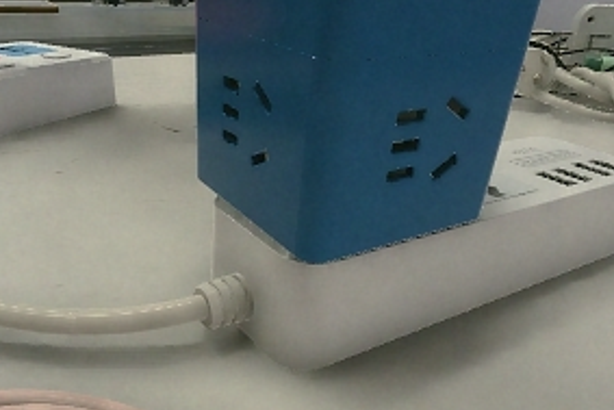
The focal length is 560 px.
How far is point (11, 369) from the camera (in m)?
0.136
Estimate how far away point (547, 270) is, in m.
0.185
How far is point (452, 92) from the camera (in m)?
0.119
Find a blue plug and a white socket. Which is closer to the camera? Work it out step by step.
Blue plug: pixel (361, 146), depth ≈ 11.2 cm
White socket: pixel (571, 224), depth ≈ 18.0 cm
Depths: 11.2 < 18.0
Closer to the camera: blue plug
